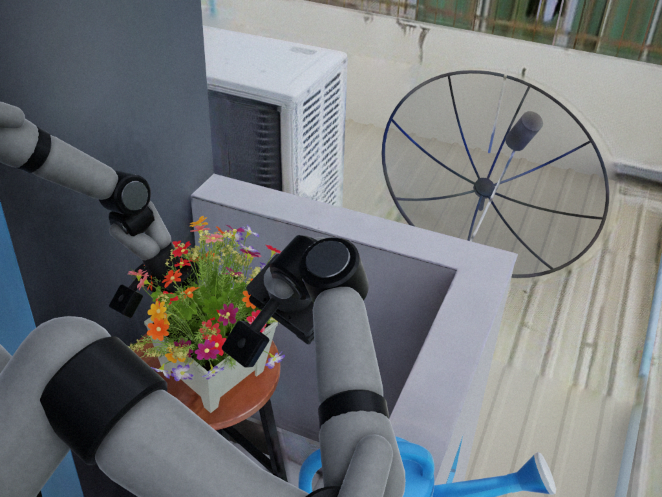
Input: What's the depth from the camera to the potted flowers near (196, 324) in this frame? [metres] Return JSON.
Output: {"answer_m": 1.25}
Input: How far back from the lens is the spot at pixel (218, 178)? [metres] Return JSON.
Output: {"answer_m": 1.74}
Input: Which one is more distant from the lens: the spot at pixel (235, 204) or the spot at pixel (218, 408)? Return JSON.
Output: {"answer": "spot at pixel (235, 204)"}
